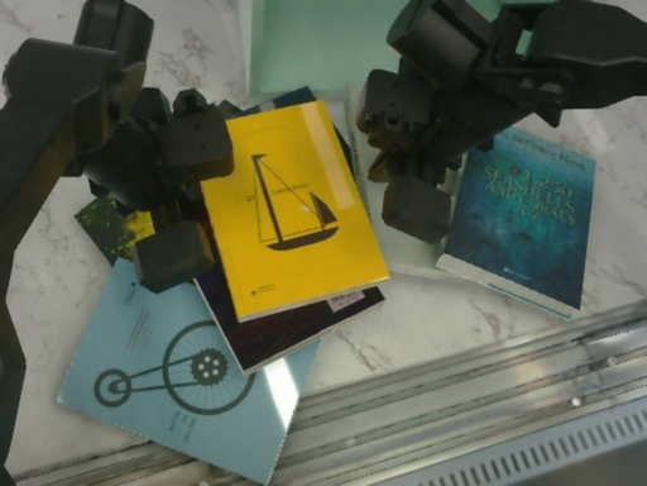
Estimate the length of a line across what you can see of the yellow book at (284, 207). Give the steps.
Actual span ≈ 14.8 cm
Edges: (212, 228), (356, 187)
Span in pixels = √((356 - 212)² + (228 - 187)²) = 150 px
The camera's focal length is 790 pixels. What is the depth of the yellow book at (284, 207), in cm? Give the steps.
Distance = focal length × actual span / span in pixels = 790 × 14.8 / 150 = 77.9 cm
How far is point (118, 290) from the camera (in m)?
0.77
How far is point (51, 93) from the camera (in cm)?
48.0
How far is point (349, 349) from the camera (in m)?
0.81
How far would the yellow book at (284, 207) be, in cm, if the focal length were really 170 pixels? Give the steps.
Distance = focal length × actual span / span in pixels = 170 × 14.8 / 150 = 16.8 cm
